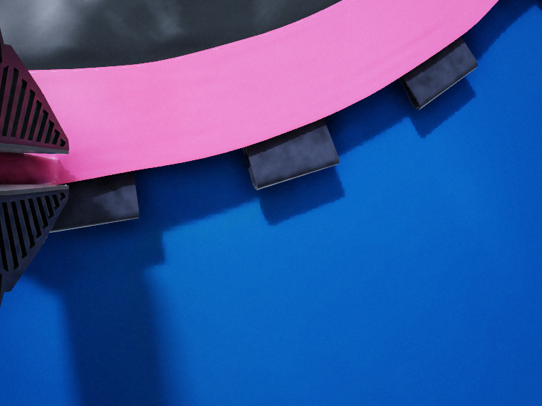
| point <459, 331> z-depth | 30 cm |
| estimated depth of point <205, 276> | 27 cm |
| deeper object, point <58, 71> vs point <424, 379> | Point <424, 379> |
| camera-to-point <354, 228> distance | 29 cm |
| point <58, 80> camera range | 23 cm |
